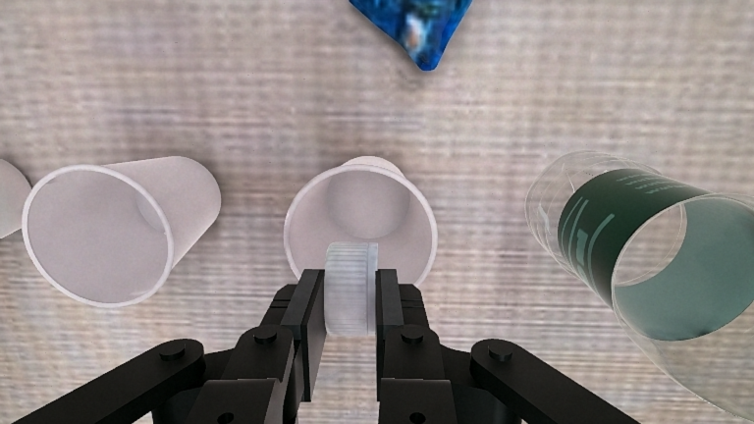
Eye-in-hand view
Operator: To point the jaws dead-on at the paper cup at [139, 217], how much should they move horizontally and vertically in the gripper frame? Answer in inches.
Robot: 5.4 to the left; 0.4 down
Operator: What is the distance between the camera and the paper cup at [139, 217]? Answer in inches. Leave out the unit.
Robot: 10.4
